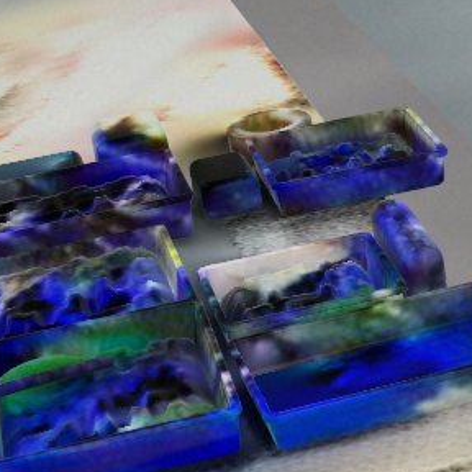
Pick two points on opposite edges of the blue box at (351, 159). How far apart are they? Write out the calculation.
Actual size ≈ 11.5 cm
Edges: (261, 178), (440, 141)
Size in the image = √((440 - 261)² + (178 - 141)²) = 183 px
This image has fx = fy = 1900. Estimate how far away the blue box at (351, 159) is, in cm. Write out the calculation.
Distance from the camera = focal length · actual size / size in the image = 1900 · 11.5 / 183 = 119.4 cm
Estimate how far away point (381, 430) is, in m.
0.902
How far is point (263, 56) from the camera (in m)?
1.488
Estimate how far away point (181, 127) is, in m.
1.354
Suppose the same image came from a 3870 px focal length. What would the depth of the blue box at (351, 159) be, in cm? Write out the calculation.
Distance from the camera = focal length · actual size / size in the image = 3870 · 11.5 / 183 = 243.2 cm
